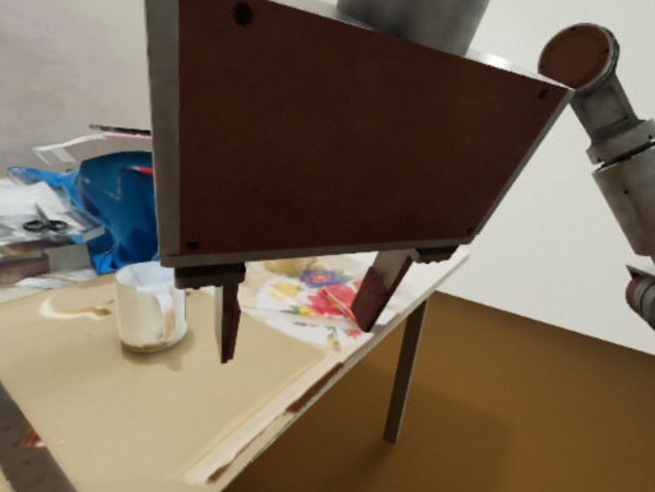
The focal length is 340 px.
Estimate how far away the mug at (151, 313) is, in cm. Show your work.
Actual size: about 12.0 cm
Edges: (146, 262), (156, 350)
Size in pixels = sqrt((156 - 146)^2 + (350 - 262)^2) = 89 px
Depth = focal length * actual size / size in pixels = 340 * 12.0 / 89 = 45.8 cm
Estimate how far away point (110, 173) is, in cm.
60.2
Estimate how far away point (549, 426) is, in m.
1.420
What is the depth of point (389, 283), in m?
0.204
